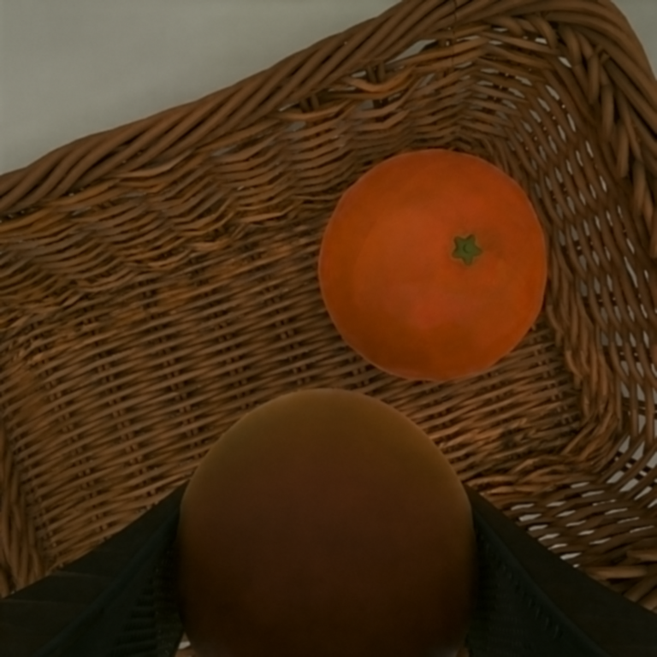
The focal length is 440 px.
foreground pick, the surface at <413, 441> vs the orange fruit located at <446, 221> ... surface at <413, 441>
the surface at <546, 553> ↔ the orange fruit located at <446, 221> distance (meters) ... 0.08
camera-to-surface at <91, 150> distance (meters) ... 0.13
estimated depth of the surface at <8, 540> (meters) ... 0.17
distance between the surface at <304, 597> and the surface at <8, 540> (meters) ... 0.16
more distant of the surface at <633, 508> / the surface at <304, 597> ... surface at <633, 508>
